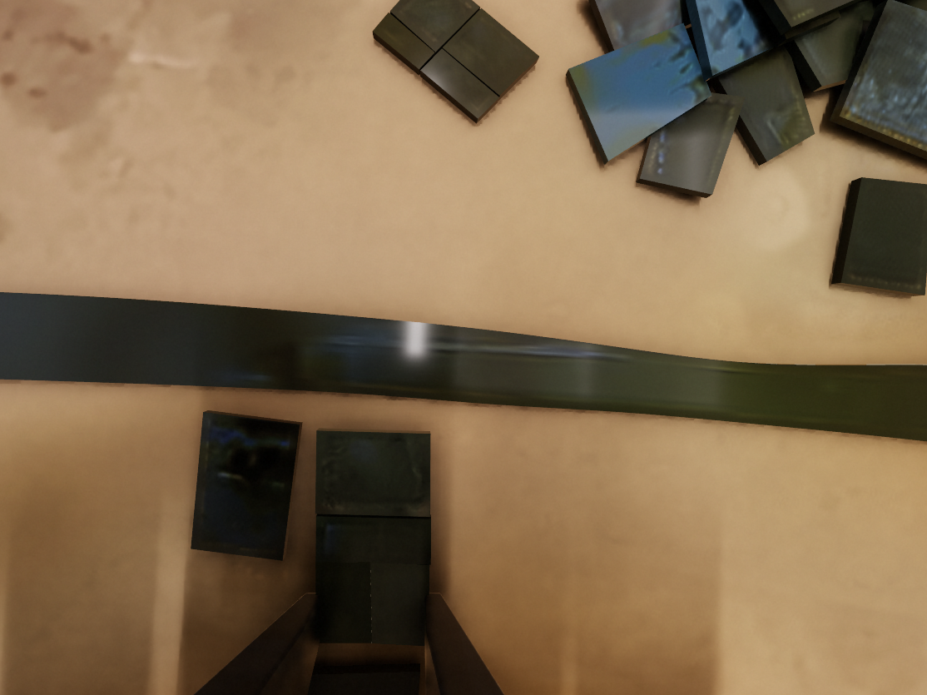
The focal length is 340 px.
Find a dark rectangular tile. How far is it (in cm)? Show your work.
Position in the image: (488, 48)
Edges: (462, 26), (520, 79)
Apparent size = √((520 - 462)² + (79 - 26)²) = 79 px
Actual size ≈ 2.1 cm
Distance from the camera = focal length · actual size / apparent size = 340 · 2.1 / 79 = 9.0 cm
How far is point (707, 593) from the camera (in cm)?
9.3
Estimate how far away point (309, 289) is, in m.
0.094
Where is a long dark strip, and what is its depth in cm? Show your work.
Position in the image: (2, 352)
Edges: (416, 397), (421, 323)
Apparent size = √((421 - 416)² + (397 - 323)²) = 74 px
Actual size ≈ 2.0 cm
Distance from the camera = focal length · actual size / apparent size = 340 · 2.0 / 74 = 9.2 cm
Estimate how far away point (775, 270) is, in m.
0.095
